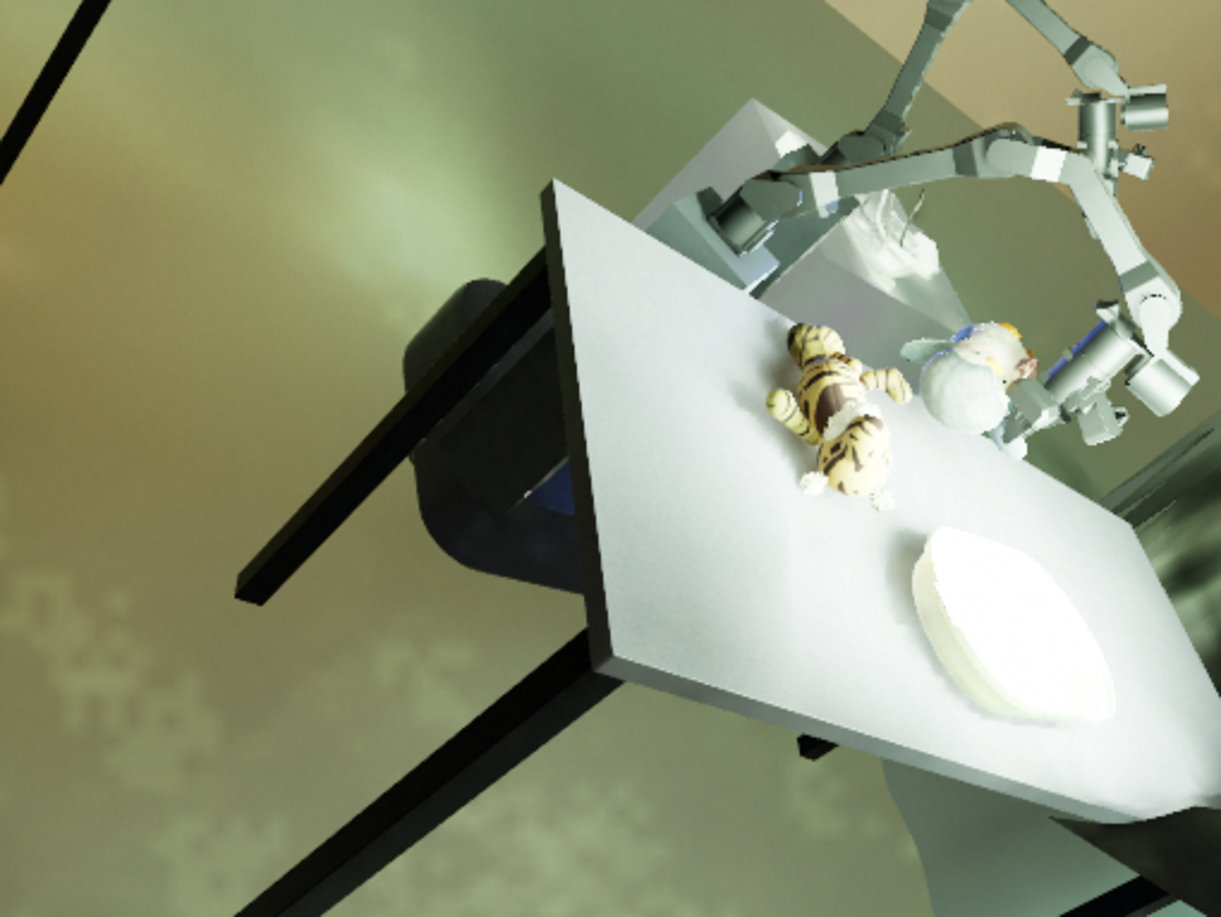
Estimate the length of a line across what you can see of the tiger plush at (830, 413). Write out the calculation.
Physical span ≈ 13.0 cm
Edges: (766, 398), (887, 427)
Span in pixels = √((887 - 766)² + (427 - 398)²) = 124 px
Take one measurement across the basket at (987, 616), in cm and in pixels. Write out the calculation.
Physical span ≈ 23.7 cm
Edges: (938, 530), (1066, 722)
Span in pixels = √((1066 - 938)² + (722 - 530)²) = 231 px
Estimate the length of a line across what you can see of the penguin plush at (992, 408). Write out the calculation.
Physical span ≈ 18.2 cm
Edges: (957, 331), (1015, 459)
Span in pixels = √((1015 - 957)² + (459 - 331)²) = 141 px
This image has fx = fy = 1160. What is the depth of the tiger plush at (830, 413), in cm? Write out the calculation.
Depth = focal length × physical span / span in pixels = 1160 × 13.0 / 124 = 121.6 cm
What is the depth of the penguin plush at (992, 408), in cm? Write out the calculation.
Depth = focal length × physical span / span in pixels = 1160 × 18.2 / 141 = 149.7 cm
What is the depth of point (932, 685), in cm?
115.2
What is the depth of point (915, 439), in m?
1.522
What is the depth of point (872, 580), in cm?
120.0
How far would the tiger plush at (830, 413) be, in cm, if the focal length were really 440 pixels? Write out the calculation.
Depth = focal length × physical span / span in pixels = 440 × 13.0 / 124 = 46.1 cm
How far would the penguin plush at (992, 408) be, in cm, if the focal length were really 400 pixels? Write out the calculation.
Depth = focal length × physical span / span in pixels = 400 × 18.2 / 141 = 51.6 cm
